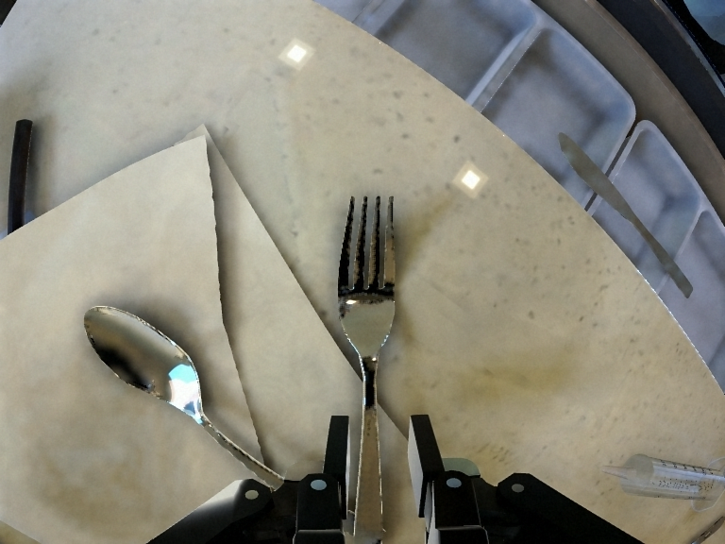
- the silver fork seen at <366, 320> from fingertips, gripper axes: left 0.005 meters / up 0.038 meters / forward 0.033 meters
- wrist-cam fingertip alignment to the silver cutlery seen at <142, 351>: left 0.116 meters / up 0.021 meters
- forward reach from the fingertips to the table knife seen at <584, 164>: 0.154 meters
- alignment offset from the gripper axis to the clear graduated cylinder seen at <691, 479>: right 0.234 meters / down 0.091 meters
